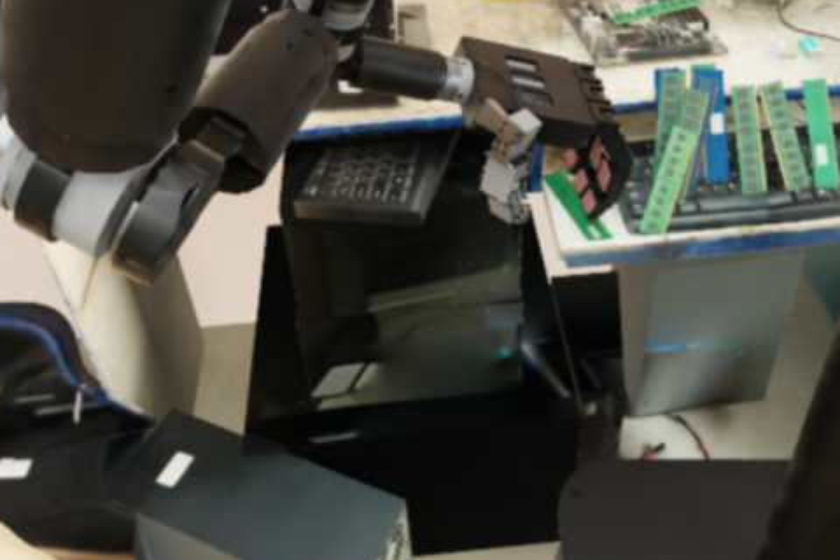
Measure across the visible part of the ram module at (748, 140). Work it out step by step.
Physical span ~ 13.1 cm
Endpoints: (742, 86), (754, 193)
Span in pixels = sqrt((754 - 742)**2 + (193 - 86)**2) = 108 px
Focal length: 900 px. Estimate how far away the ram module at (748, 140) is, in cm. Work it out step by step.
Distance = focal length * physical span / span in pixels = 900 * 13.1 / 108 = 109.2 cm
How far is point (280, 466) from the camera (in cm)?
126.9
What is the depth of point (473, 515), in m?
1.438
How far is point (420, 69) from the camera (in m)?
0.855
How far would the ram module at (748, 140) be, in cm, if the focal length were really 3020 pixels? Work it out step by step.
Distance = focal length * physical span / span in pixels = 3020 * 13.1 / 108 = 366.3 cm
